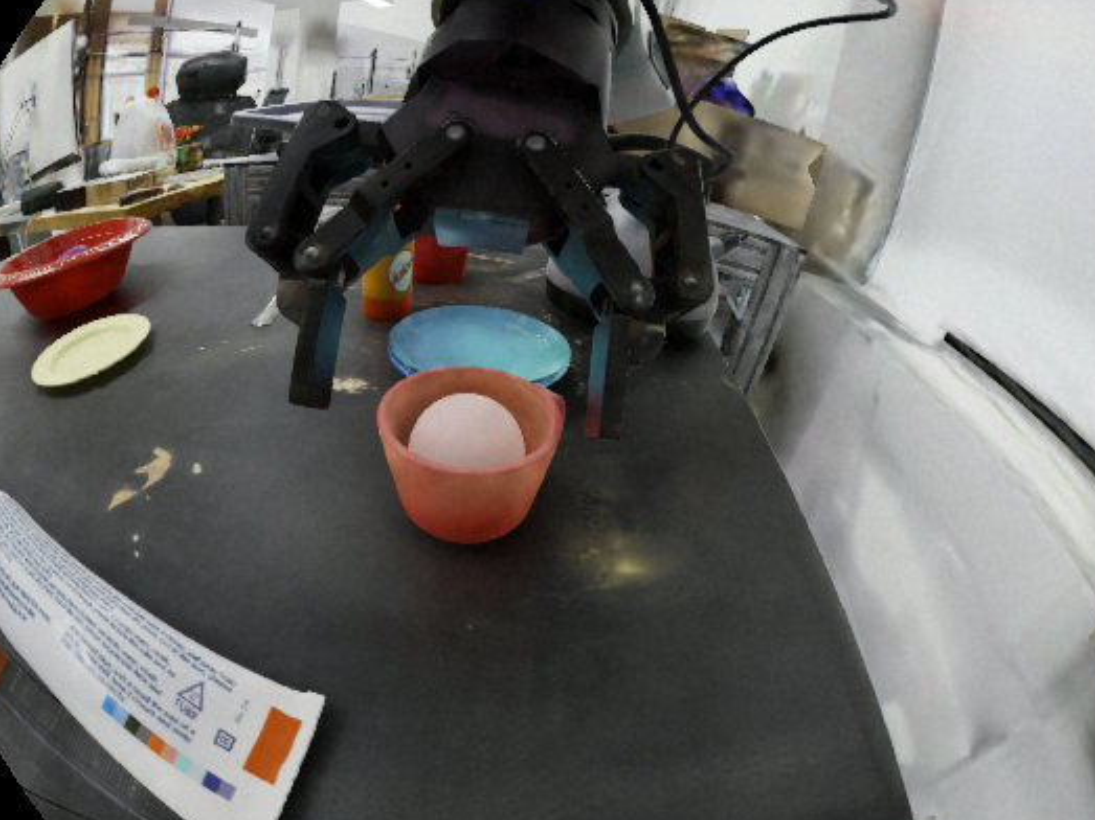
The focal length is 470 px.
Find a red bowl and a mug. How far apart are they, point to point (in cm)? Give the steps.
Red bowl: pixel (74, 293), depth ≈ 20.1 cm
Mug: pixel (478, 507), depth ≈ 13.1 cm
Offset across the image ≈ 39.3 cm
Depth offset = 20.1 − 13.1 = 7.0 cm
Total distance = √(offset across the image² + depth offset²) = √(39.3² + 7.0²) = 39.9 cm
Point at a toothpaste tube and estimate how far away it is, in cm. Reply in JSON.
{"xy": [174, 697], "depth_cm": 6.6}
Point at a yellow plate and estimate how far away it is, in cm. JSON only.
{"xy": [65, 354], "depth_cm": 16.9}
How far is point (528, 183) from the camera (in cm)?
13.4
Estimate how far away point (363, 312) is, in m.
0.277
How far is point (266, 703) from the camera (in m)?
0.080
